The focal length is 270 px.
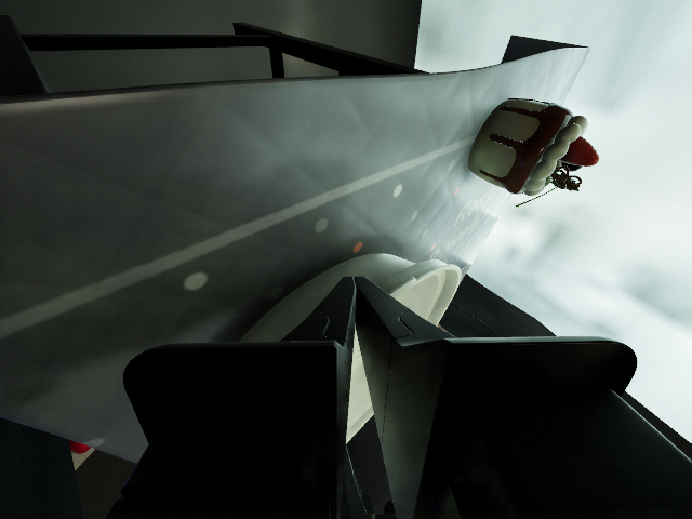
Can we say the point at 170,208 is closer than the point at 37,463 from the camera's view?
Yes

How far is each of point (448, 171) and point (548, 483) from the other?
8.32 inches

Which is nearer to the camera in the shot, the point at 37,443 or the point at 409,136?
the point at 409,136

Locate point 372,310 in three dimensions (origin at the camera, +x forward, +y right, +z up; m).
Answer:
(0.076, 0.007, -0.014)

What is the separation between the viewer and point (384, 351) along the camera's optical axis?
0.066m

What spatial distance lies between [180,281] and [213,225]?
0.085 feet

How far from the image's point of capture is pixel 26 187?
0.202 ft

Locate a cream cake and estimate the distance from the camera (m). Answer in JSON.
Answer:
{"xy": [502, 147], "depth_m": 0.195}

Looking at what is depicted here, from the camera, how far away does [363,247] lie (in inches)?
7.40

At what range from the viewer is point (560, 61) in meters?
0.242

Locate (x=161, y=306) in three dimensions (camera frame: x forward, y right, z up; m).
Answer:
(0.103, -0.071, -0.018)

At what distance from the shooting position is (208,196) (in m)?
0.092

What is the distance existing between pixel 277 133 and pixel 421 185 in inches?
4.88

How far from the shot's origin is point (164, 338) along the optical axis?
0.113 metres

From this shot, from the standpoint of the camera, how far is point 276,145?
9.9 cm

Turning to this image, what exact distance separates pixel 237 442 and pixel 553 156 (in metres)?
0.228

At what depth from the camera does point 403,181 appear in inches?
6.82
